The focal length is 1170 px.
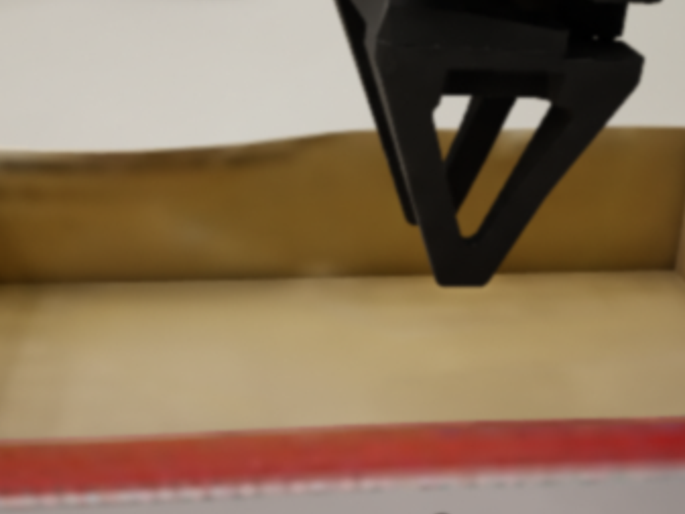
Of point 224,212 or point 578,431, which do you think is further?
point 224,212

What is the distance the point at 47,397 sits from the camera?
0.41 metres

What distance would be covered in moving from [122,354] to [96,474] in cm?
17.0

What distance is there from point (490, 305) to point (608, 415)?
0.09 metres

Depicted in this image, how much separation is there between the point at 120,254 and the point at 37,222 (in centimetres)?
3.6

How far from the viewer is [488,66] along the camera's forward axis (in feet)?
0.91

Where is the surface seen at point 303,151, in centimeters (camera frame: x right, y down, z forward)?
(-1.6, -4.3, 48.0)

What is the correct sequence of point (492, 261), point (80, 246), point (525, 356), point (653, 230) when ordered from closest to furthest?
1. point (492, 261)
2. point (525, 356)
3. point (80, 246)
4. point (653, 230)

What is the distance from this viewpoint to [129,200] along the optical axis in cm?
47.7

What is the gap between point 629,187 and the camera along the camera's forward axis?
20.09 inches

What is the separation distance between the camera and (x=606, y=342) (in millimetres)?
467

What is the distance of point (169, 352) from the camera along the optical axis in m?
0.45

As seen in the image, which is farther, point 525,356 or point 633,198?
point 633,198

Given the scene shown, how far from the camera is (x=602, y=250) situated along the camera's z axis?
522 millimetres

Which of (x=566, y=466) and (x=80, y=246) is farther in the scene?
(x=80, y=246)

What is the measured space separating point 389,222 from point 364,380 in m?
0.09

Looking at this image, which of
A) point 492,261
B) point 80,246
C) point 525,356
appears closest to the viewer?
point 492,261

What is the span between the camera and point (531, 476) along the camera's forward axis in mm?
293

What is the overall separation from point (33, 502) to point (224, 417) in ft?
0.44

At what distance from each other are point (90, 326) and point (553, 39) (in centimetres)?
24.9

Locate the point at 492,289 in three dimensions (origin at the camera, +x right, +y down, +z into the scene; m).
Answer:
(0.065, 0.014, 0.505)

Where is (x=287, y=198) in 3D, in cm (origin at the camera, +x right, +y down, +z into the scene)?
(-2.3, -2.5, 48.8)

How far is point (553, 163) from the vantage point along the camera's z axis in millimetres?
303
